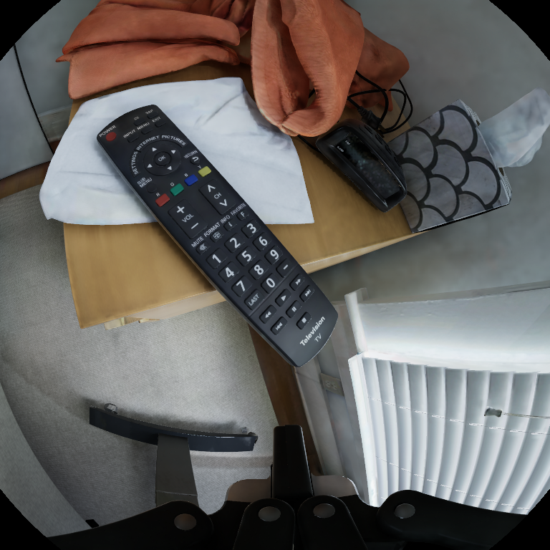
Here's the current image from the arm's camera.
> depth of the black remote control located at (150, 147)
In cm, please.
12.1 centimeters
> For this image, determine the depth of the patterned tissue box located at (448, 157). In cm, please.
17.8 centimeters
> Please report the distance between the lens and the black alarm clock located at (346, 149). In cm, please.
18.9 centimeters
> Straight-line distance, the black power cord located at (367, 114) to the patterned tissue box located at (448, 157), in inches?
4.4 inches
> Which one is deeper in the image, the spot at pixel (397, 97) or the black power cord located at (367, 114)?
The spot at pixel (397, 97)
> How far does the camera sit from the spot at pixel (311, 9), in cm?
11.0 centimeters
